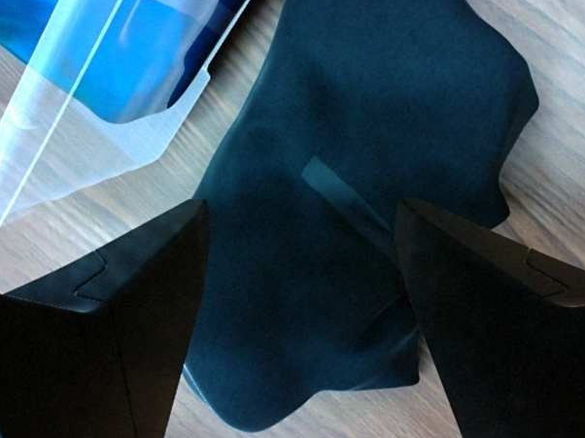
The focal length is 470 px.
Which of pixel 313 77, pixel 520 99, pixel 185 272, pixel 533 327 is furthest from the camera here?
pixel 313 77

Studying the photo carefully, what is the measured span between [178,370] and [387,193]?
0.137 metres

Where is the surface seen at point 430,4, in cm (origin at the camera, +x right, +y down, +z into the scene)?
(5.7, -8.9, 19.5)

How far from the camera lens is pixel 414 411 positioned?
26.6 cm

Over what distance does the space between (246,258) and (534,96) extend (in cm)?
14.3

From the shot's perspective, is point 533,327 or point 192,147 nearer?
point 533,327

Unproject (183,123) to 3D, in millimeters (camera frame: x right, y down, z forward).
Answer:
(-63, -54, 271)

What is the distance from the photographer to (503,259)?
7.1cm

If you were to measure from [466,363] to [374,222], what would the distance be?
133mm

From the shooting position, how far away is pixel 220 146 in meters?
0.245

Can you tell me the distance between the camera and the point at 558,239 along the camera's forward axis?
0.749 ft

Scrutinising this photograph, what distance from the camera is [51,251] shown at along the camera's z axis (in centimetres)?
31.5

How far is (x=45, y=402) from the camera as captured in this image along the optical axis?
4.5cm

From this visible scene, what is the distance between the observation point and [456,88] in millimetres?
191

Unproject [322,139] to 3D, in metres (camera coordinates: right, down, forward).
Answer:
(0.013, -0.036, 0.212)

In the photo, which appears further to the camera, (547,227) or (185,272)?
(547,227)

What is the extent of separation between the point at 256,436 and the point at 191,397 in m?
0.048

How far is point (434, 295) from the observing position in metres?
0.088

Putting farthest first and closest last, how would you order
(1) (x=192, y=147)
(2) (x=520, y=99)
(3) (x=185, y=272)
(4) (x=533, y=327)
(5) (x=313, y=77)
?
(1) (x=192, y=147) → (5) (x=313, y=77) → (2) (x=520, y=99) → (3) (x=185, y=272) → (4) (x=533, y=327)

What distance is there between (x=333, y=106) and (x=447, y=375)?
152mm

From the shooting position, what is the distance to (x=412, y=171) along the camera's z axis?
0.201 m

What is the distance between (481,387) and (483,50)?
155mm

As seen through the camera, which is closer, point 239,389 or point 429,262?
point 429,262
